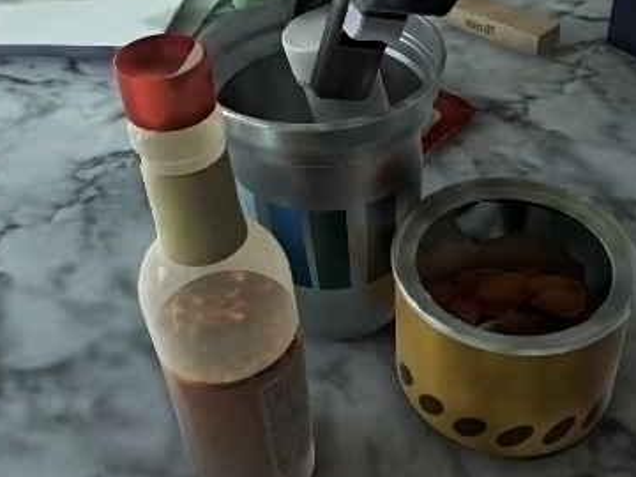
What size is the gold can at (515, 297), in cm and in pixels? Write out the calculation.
Actual size ≈ 10.5 cm
Endpoints: (515, 177), (515, 460)
Apparent size = 460 − 177 = 283 px
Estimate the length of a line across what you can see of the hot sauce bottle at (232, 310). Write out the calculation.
Actual size ≈ 4.3 cm
Endpoints: (148, 330), (294, 297)
Apparent size = √((294 − 148)² + (330 − 297)²) = 150 px
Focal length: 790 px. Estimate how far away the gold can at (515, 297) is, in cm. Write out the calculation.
Depth = focal length × actual size ÷ apparent size = 790 × 10.5 ÷ 283 = 29.3 cm
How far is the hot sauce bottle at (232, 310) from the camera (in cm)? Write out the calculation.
Depth = focal length × actual size ÷ apparent size = 790 × 4.3 ÷ 150 = 22.6 cm
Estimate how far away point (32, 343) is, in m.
0.352
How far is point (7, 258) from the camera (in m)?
0.398
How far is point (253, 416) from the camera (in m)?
0.239
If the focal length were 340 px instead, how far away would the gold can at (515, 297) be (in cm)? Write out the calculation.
Depth = focal length × actual size ÷ apparent size = 340 × 10.5 ÷ 283 = 12.6 cm
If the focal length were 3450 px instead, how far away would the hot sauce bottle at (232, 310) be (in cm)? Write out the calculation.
Depth = focal length × actual size ÷ apparent size = 3450 × 4.3 ÷ 150 = 98.9 cm
